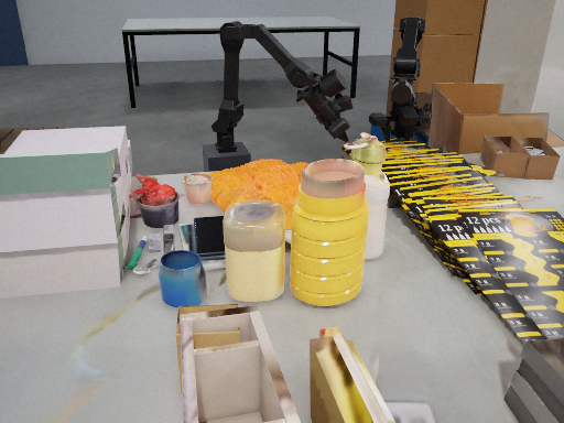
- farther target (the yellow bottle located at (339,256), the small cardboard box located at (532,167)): the small cardboard box
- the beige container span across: 0.11 m
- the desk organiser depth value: 0.66 m
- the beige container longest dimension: 0.18 m
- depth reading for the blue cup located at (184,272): 0.89 m
